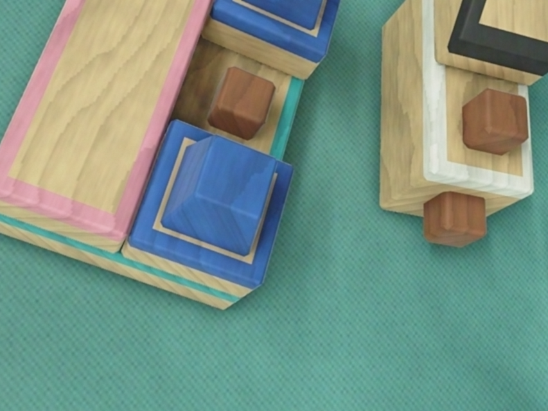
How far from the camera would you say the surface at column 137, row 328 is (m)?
~0.187m

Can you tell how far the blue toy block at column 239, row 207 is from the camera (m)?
~0.153m

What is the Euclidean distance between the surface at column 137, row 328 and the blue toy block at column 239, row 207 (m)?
~0.053m

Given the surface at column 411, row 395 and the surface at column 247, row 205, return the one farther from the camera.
the surface at column 411, row 395

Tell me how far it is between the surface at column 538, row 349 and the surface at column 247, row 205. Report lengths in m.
~0.118m

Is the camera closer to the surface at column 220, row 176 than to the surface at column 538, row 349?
yes

